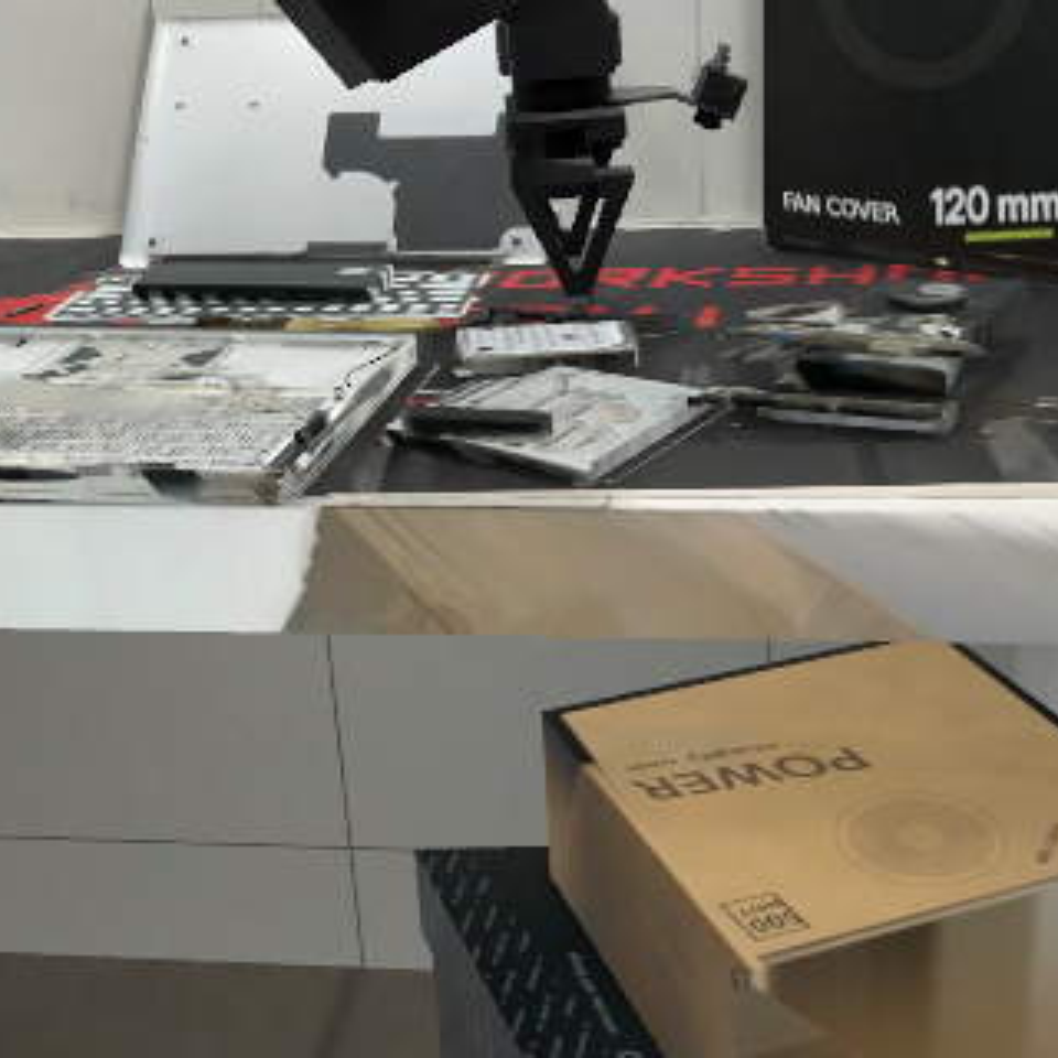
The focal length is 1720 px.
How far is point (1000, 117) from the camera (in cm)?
112.1
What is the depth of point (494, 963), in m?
0.910
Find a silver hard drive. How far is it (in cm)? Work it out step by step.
Position in the image: (481, 348)
Endpoints: (456, 352), (637, 343)
Size in pixels = sqrt((637 - 456)^2 + (352 - 343)^2) = 181 px
True size: about 10.8 cm
Depth = focal length * true size / size in pixels = 1720 * 10.8 / 181 = 102.6 cm
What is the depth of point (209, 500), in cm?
84.0
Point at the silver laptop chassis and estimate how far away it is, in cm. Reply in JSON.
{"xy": [84, 428], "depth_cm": 92.3}
